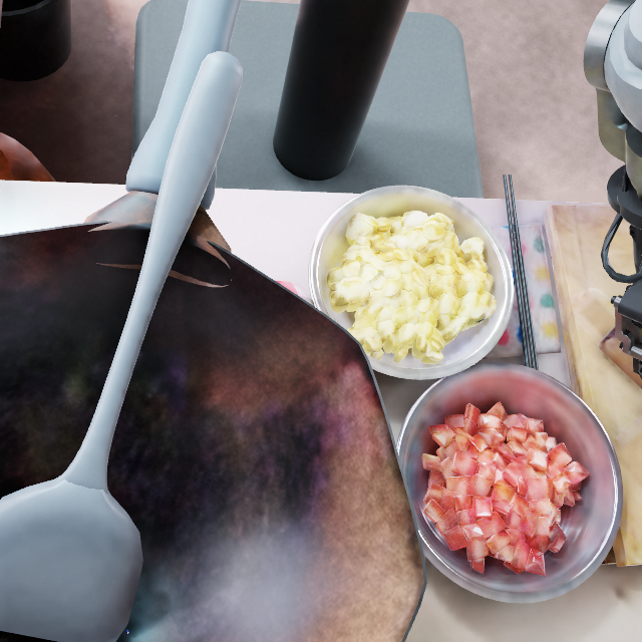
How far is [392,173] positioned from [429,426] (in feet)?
2.444

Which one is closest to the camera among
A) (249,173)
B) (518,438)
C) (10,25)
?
(518,438)

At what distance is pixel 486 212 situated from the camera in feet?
2.592

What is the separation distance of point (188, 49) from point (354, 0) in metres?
0.525

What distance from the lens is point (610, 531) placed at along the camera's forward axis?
0.645m

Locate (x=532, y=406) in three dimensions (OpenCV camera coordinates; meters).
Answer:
(0.177, 0.072, 0.703)

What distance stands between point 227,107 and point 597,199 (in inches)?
55.80

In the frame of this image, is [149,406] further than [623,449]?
No

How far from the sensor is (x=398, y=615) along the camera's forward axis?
0.421 meters

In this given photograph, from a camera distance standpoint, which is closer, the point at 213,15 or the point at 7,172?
the point at 213,15

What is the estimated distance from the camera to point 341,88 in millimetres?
1101

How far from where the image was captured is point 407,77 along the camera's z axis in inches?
56.06

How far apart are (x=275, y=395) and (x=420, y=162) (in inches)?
37.29

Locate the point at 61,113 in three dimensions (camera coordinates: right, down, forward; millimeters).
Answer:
(-492, -393, 1592)

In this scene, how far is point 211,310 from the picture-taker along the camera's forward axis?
0.489 metres

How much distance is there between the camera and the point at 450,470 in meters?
0.667

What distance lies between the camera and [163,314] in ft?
1.625
